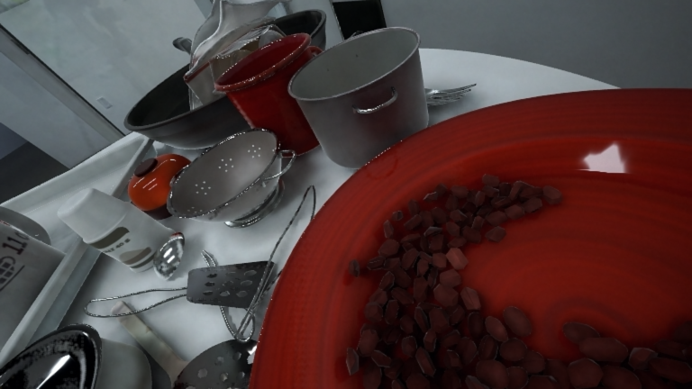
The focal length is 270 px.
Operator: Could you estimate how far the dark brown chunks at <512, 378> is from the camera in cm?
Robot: about 9 centimeters
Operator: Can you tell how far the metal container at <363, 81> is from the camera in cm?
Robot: about 24 centimeters
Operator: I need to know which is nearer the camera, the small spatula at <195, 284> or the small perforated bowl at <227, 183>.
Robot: the small spatula
